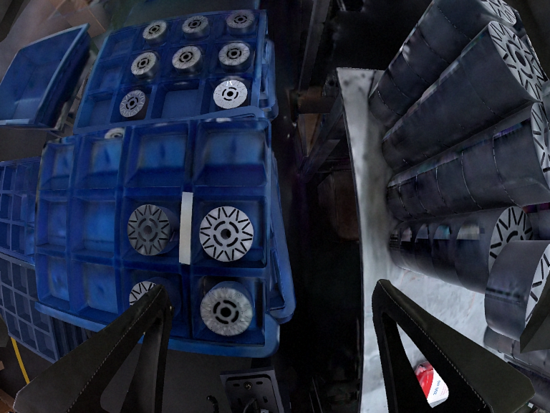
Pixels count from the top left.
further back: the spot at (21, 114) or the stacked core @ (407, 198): The spot at (21, 114)
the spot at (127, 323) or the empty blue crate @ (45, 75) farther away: The empty blue crate @ (45, 75)
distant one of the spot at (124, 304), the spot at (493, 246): The spot at (124, 304)
